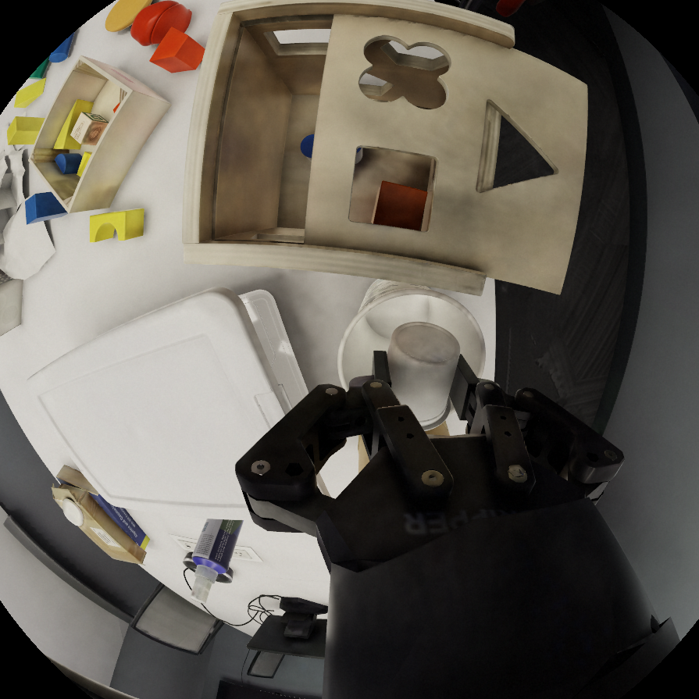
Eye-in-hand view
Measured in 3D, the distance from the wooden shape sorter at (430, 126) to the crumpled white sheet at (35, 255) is 505 mm.
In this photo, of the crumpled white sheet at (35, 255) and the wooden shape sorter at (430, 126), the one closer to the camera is the wooden shape sorter.
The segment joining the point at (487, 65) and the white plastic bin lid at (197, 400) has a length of 255 mm.
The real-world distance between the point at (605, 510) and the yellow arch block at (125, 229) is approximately 1969 mm.
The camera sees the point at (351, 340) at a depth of 202 mm.
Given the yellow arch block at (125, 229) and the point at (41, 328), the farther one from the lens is the point at (41, 328).
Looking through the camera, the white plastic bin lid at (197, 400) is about 182 mm away.
